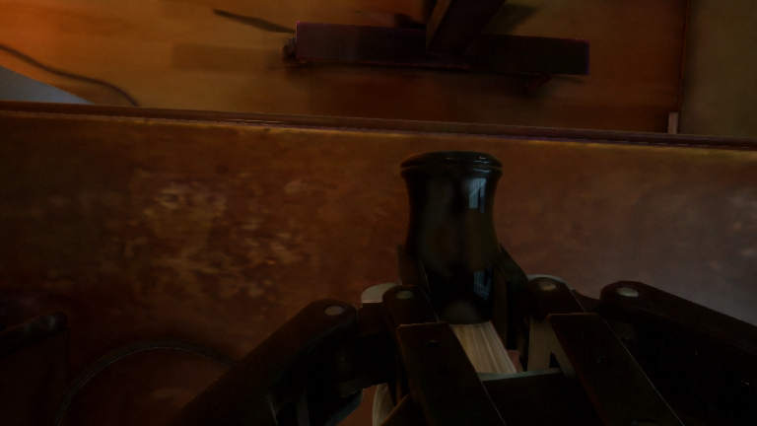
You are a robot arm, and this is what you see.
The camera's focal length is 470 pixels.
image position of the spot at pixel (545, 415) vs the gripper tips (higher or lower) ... Lower
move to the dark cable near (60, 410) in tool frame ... Left 16.2 cm, down 7.5 cm, forward 2.1 cm
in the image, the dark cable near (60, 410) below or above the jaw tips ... Below
